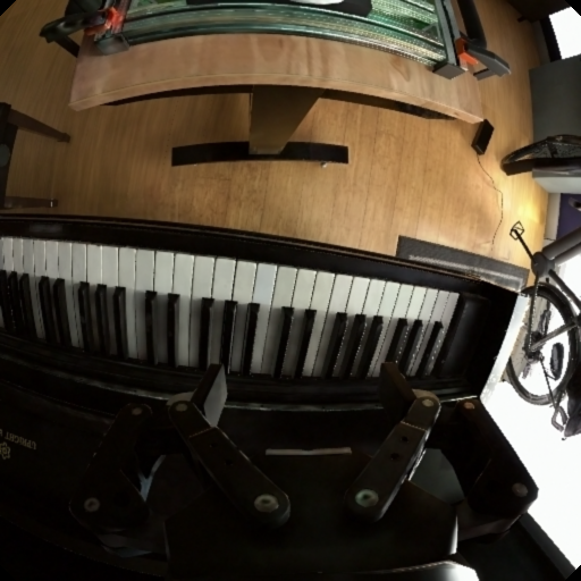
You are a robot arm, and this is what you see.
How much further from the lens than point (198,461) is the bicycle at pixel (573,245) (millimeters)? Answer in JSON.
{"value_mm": 681}
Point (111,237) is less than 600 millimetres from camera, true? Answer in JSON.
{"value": true}
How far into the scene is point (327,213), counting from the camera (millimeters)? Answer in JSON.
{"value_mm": 1058}
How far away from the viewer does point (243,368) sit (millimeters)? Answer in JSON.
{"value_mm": 333}
